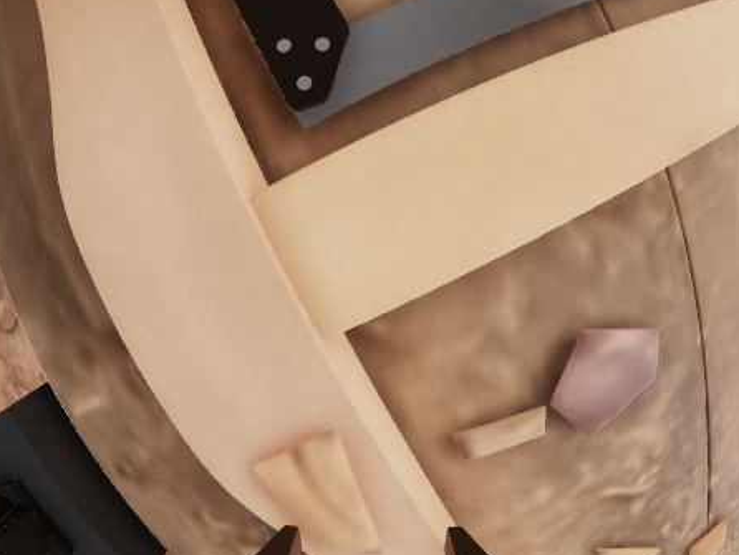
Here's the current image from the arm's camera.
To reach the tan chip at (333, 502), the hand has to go left.
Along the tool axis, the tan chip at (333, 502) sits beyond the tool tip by 1.5cm.
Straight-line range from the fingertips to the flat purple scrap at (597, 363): 10.4cm.
